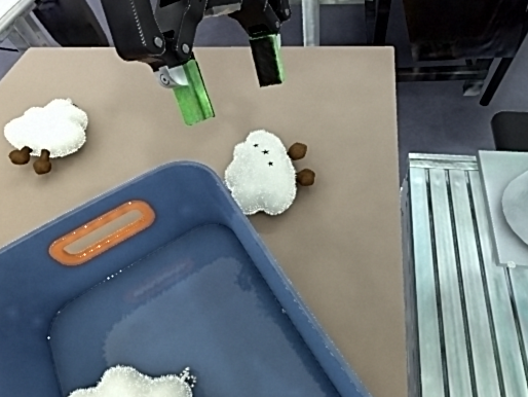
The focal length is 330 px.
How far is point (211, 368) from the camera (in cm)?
25.8
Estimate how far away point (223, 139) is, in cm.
40.4
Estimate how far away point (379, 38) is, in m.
1.414
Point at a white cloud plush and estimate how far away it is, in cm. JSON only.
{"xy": [40, 127], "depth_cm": 38.7}
